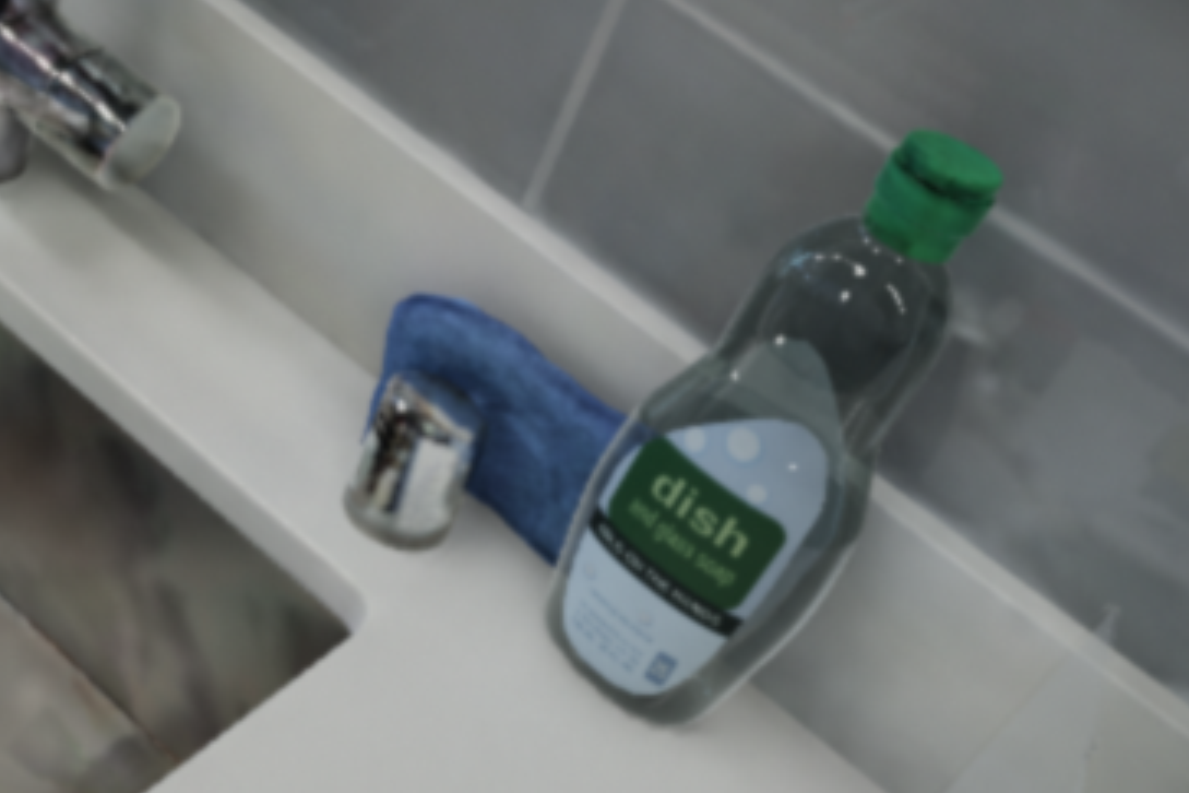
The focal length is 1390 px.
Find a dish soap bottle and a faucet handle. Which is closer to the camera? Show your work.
Dish soap bottle: at (781, 444), depth: about 41.9 cm
Faucet handle: at (90, 126), depth: about 51.4 cm
Compare the depths: 41.9 < 51.4
Answer: dish soap bottle
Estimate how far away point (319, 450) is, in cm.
53.6
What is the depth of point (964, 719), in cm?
48.3
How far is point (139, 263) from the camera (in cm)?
57.8
